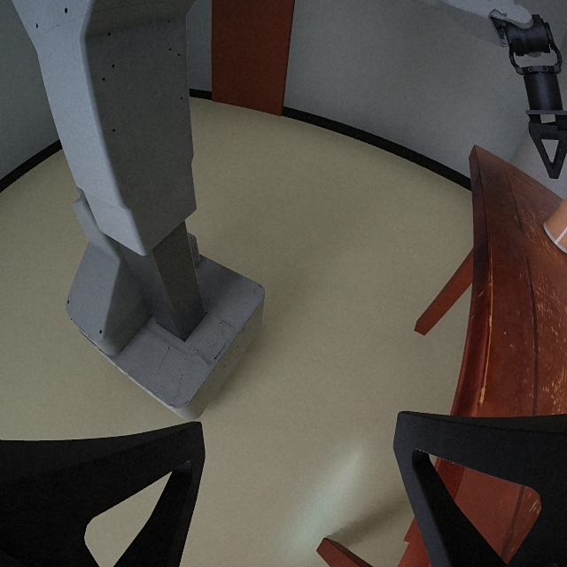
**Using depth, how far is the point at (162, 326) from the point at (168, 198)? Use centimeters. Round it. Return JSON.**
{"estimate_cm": 50}

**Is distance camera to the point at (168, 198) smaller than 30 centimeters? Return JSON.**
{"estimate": false}

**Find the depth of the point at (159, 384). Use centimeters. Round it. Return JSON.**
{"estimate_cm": 75}

